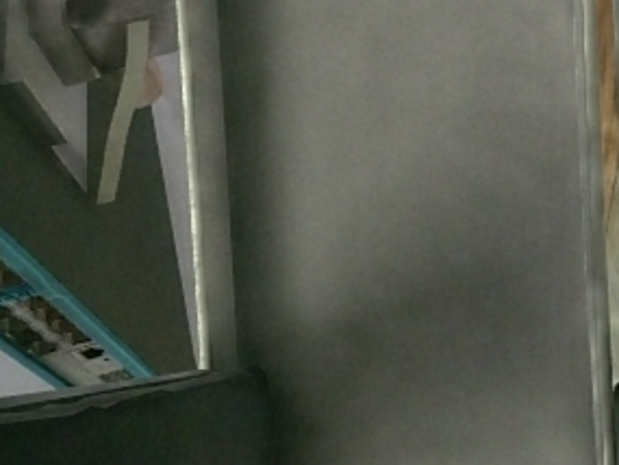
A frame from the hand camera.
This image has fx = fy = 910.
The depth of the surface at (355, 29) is 3.8 in.
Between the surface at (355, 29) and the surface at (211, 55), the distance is 0.6 in.
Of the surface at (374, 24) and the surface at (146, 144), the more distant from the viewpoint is the surface at (146, 144).
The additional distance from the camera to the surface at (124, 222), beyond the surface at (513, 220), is 18.0 in.
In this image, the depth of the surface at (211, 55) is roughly 4.0 in.
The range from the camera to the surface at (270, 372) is 4.0 in.
